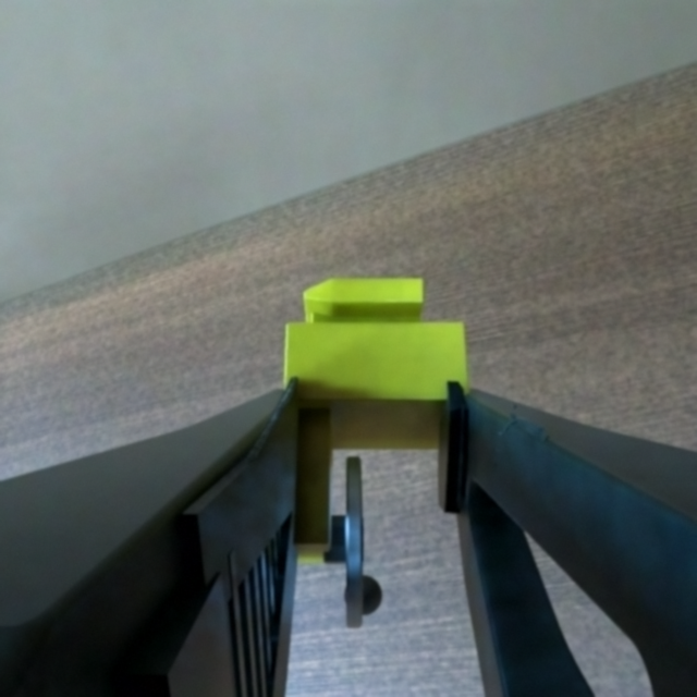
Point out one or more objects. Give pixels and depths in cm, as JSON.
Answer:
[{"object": "yellow-green block", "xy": [371, 371], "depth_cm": 9.3}]

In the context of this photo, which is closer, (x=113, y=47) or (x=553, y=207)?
(x=113, y=47)

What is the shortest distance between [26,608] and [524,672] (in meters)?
0.063

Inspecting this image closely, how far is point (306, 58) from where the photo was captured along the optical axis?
361mm

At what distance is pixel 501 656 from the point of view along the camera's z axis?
76 millimetres

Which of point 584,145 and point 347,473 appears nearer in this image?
point 347,473

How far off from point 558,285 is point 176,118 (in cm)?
22.2

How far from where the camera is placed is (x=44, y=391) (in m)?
0.465

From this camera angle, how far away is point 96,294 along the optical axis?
0.486 m

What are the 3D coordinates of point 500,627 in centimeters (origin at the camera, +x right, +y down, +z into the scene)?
(1.7, 3.1, 7.8)

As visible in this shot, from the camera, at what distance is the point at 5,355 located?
49.4 cm

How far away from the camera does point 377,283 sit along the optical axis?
0.101 m

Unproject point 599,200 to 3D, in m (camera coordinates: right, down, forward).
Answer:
(0.131, -0.077, 0.370)

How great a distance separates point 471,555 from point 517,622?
0.035 ft

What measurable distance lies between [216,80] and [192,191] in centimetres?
8.7

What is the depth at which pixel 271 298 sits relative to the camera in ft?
1.396

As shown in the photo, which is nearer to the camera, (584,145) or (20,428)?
(584,145)

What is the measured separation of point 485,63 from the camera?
1.225 ft
